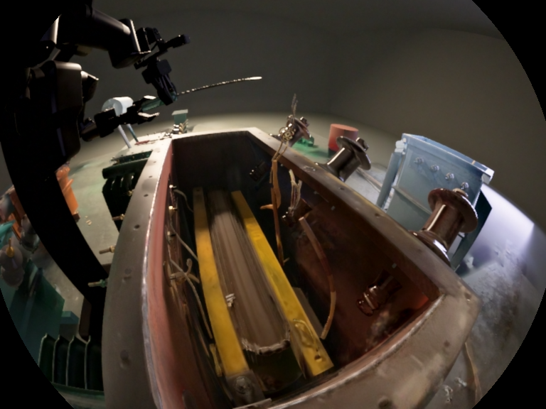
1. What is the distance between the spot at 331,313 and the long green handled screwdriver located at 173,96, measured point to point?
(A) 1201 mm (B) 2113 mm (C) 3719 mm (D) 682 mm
D
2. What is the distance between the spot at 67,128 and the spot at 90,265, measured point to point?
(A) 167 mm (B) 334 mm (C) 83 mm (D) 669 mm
D
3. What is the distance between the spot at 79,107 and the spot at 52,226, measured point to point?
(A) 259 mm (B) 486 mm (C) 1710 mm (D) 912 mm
B
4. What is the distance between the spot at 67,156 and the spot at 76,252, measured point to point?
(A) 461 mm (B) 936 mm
A
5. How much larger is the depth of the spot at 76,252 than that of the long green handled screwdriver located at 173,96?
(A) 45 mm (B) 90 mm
B
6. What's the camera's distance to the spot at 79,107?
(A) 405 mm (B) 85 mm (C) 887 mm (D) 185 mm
A
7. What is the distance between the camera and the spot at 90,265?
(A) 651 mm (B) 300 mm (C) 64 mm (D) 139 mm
A
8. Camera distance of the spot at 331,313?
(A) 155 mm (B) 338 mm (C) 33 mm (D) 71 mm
B
